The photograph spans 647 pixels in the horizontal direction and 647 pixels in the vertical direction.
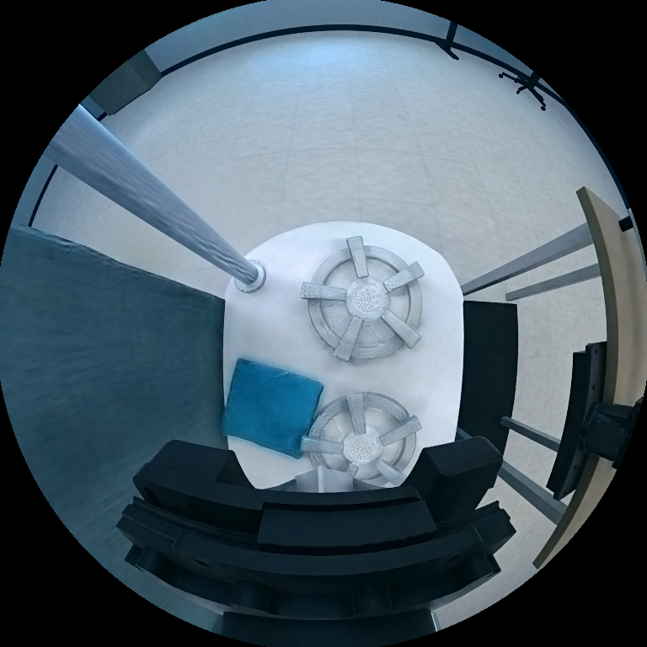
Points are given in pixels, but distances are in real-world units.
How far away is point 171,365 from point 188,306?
2.31 inches

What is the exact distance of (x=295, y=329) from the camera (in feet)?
0.827

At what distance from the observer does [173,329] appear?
169mm

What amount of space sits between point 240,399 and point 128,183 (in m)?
0.239

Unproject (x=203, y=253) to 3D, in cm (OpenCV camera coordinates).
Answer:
(-9.2, -5.3, 15.1)

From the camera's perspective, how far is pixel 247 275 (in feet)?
0.746

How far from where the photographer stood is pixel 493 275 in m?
0.474

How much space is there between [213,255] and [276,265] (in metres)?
0.105

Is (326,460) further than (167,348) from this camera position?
Yes

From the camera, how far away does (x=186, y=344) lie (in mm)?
187

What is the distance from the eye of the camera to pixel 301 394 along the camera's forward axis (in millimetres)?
239

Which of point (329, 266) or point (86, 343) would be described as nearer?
point (86, 343)

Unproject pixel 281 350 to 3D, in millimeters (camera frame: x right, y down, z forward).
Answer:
(-47, 31, 251)

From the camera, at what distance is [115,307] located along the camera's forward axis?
0.104 m

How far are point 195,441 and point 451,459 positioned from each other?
23.6 cm

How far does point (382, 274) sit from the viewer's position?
0.248m
